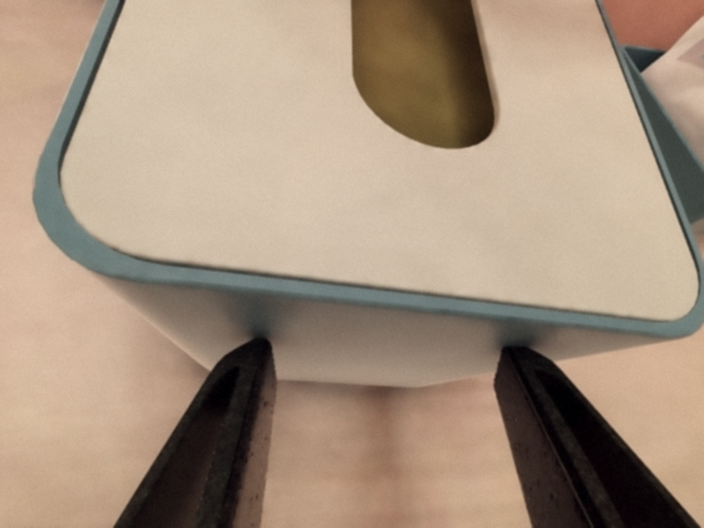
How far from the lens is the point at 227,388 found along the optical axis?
0.07m

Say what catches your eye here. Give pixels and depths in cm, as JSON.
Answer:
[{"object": "blue grey tissue box", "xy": [403, 325], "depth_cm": 7.0}]

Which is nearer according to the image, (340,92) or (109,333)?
(340,92)

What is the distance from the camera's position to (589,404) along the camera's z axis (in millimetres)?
68

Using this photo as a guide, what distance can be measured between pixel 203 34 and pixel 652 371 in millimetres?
217

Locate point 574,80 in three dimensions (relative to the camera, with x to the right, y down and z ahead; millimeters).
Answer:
(52, -43, 99)

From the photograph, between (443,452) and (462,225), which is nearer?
(462,225)

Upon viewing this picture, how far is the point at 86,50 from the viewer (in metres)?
0.07

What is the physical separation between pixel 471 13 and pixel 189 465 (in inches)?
5.47

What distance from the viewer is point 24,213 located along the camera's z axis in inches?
5.56

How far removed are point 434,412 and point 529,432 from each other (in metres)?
0.09

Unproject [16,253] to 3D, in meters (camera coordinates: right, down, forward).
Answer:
(-0.107, -0.003, 0.135)

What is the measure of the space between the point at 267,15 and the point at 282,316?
5.7cm

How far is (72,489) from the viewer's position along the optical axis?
113mm

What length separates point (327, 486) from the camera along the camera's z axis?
0.13 m

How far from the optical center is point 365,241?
0.06m

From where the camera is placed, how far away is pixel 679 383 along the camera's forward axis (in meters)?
0.19

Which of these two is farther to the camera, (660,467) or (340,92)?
(660,467)
